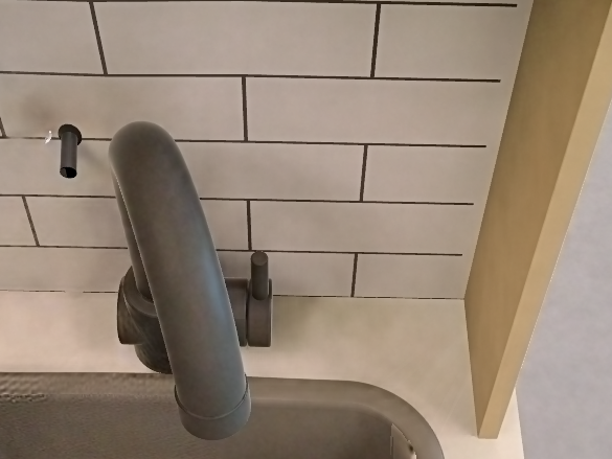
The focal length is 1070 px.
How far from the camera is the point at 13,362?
500 millimetres

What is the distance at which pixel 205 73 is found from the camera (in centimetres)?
40.9

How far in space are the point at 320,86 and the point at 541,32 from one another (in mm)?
90

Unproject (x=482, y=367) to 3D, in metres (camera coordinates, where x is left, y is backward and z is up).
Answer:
(-0.078, -0.470, -0.061)

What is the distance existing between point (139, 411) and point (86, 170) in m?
0.118

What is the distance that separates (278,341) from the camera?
510 mm

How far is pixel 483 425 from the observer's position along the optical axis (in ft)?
1.542

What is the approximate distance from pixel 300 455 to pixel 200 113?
18.8cm

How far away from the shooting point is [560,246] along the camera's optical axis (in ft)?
1.207

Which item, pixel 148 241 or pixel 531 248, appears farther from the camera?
pixel 531 248

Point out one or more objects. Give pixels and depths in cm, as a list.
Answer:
- tap lever (262,321): 47.0 cm
- tap spout (178,217): 33.5 cm

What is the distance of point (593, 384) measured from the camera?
1.280 m

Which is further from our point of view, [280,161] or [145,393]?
[145,393]

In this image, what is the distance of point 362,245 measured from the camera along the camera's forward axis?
0.493 meters

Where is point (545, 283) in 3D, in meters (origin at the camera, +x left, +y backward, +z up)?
(-0.086, -0.385, -0.020)

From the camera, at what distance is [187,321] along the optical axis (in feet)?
1.095

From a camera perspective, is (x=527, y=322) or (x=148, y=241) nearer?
(x=148, y=241)

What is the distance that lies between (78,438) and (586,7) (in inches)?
12.80
